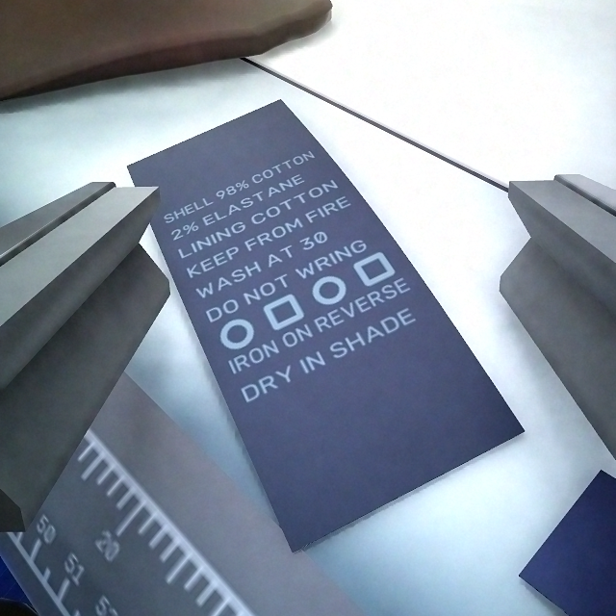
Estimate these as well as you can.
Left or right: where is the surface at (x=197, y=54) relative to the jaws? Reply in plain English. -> Measured against the claw, the surface at (x=197, y=54) lies left.
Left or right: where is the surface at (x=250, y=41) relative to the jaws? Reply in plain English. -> Measured against the claw, the surface at (x=250, y=41) lies left.
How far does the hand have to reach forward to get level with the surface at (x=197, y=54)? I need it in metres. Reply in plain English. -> To be level with the surface at (x=197, y=54), the gripper must still advance 0.065 m.
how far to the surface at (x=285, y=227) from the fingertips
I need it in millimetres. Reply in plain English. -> The distance separating the surface at (x=285, y=227) from the fingertips is 14 mm.
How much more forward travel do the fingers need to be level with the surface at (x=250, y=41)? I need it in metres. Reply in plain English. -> Projected onto the approach axis, the distance from the fingertips to the surface at (x=250, y=41) comes to 0.063 m.
